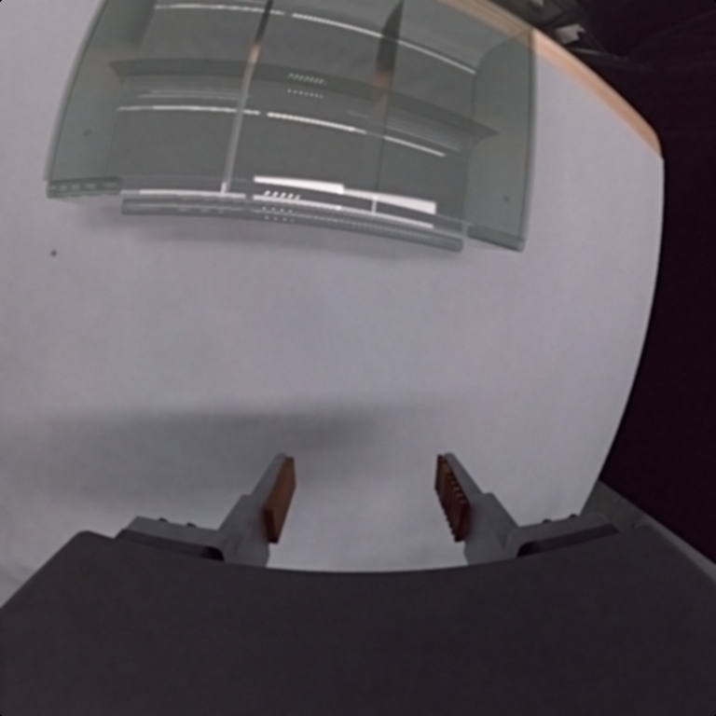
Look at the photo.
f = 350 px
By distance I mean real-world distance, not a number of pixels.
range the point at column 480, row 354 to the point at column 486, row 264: 5.4 cm
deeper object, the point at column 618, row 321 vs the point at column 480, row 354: the point at column 618, row 321
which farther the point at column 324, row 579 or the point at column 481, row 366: the point at column 481, row 366
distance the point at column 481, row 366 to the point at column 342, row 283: 10.1 cm
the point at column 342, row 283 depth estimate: 16.1 cm
